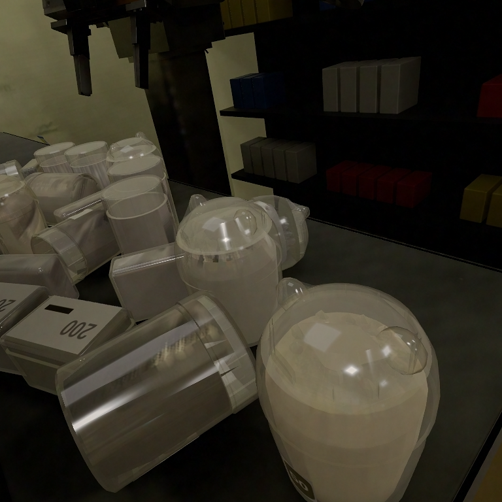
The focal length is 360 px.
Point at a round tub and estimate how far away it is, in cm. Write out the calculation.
Position in the image: (106, 391)
Opposite edges: (110, 339), (172, 454)
Span in the image = sqrt((172 - 110)^2 + (454 - 339)^2) = 131 px
Physical span ≈ 6.5 cm
Depth = focal length * physical span / span in the image = 360 * 6.5 / 131 = 17.9 cm
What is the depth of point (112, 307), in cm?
24.7
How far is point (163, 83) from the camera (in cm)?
92.7
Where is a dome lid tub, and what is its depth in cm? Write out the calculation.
Position in the image: (374, 454)
Opposite edges: (265, 416), (435, 420)
Span in the image = sqrt((435 - 265)^2 + (420 - 416)^2) = 170 px
Physical span ≈ 6.1 cm
Depth = focal length * physical span / span in the image = 360 * 6.1 / 170 = 12.9 cm
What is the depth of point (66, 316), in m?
0.247
